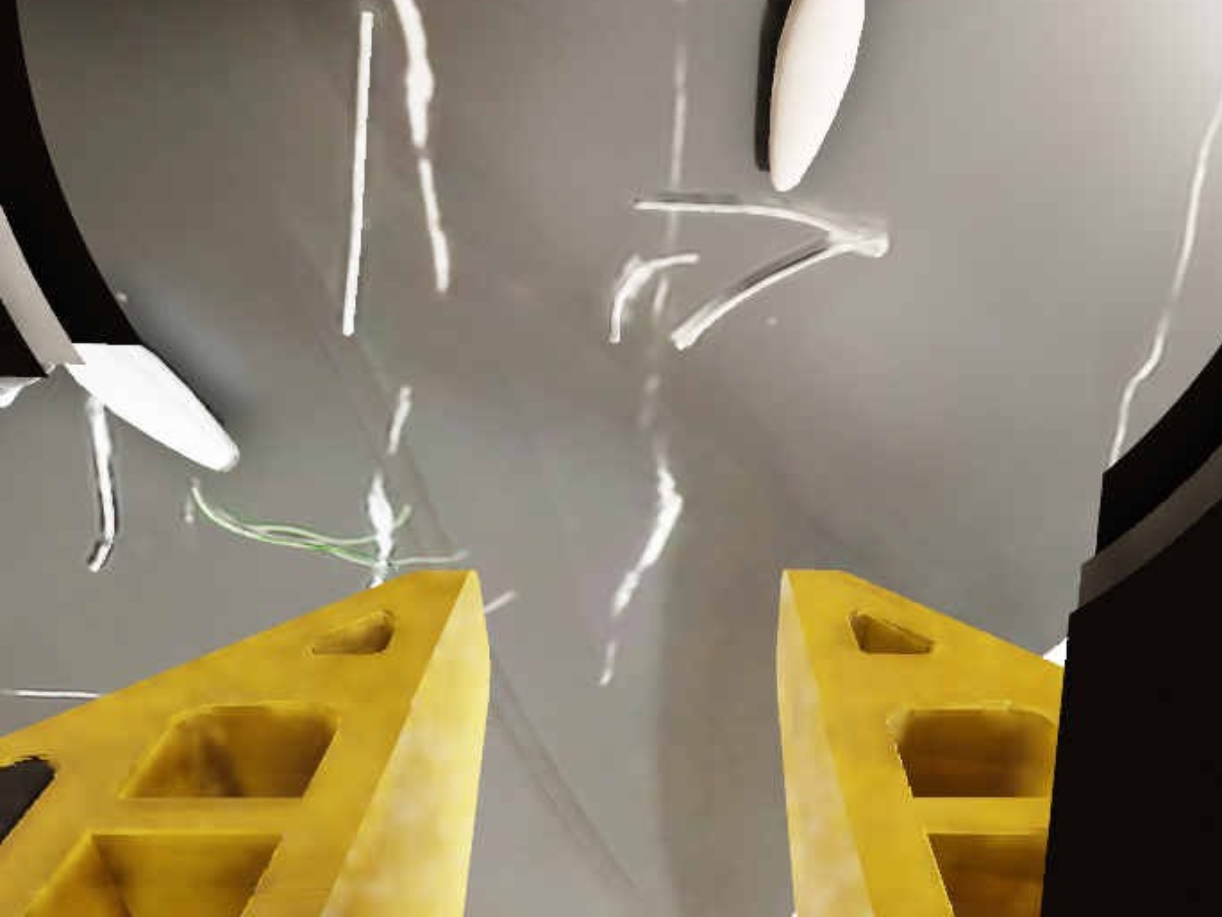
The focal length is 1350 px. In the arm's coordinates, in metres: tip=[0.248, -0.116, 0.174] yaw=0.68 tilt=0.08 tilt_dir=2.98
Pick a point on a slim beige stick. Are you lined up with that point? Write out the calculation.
Slim beige stick: at (804, 108)
Where the gripper would land: (696, 83)
Error right in the picture ≈ 0.015 m
Error up in the picture ≈ -0.001 m
Picture right, in the arm's axes = (cos(yaw), sin(yaw)) = (cos(0.68), sin(0.68)) = (0.778, 0.629)
Picture up, in the arm's axes = (-sin(yaw), cos(yaw)) = (-0.629, 0.778)
Move = error right × picture right + error up × picture up = 0.015 × (0.778, 0.629) + (-0.001) × (-0.629, 0.778) = (0.012, 0.009) m
Target = tip + move = (0.248, -0.116) + (0.012, 0.009) = (0.260, -0.107) m
Length of the move = √(0.012² + 0.009²) = 0.015 m
Lined up (within 0.02 m)? 0.015 < 0.02, so yes
